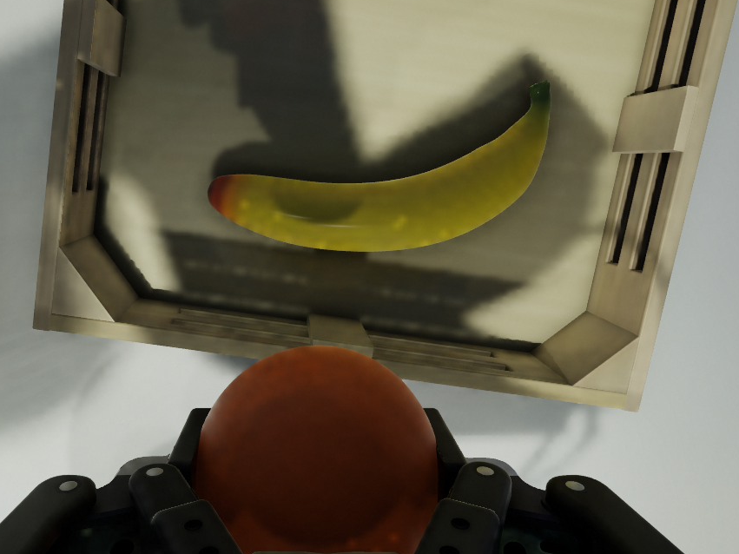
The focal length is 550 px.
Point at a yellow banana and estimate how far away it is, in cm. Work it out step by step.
Location: (511, 168)
Edge pixels: (253, 231), (545, 146)
Size in pixels = sqrt((545 - 253)^2 + (231 - 146)^2) = 304 px
Real size ≈ 15.2 cm
Distance = focal length * real size / size in pixels = 550 * 15.2 / 304 = 27.5 cm
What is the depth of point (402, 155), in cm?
30.2
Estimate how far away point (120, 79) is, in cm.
29.3
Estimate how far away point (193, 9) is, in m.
0.289
